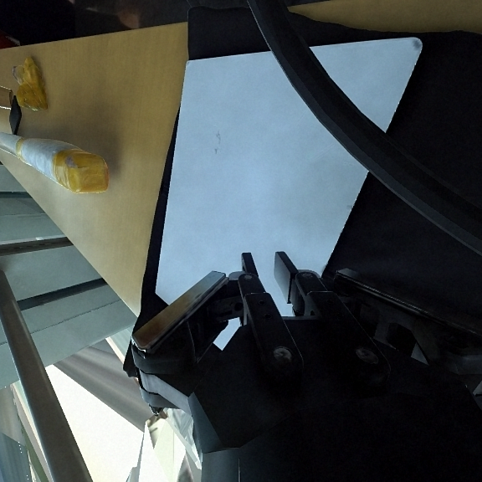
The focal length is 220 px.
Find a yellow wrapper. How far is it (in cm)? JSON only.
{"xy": [36, 98], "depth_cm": 57.1}
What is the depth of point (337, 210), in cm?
16.3
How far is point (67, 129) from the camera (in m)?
0.514
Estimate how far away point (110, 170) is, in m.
0.413
